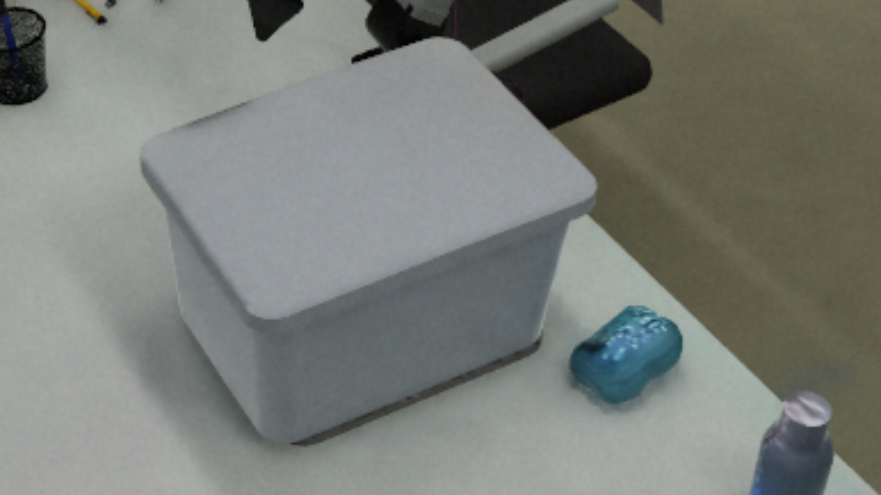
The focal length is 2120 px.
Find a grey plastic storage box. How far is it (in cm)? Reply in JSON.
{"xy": [318, 274], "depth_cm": 212.6}
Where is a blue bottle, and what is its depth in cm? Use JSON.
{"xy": [781, 491], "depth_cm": 208.4}
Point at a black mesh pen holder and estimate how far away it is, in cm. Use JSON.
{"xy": [5, 71], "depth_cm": 271.2}
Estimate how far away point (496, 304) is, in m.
2.277
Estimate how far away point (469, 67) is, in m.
2.389
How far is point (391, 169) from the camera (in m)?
2.249
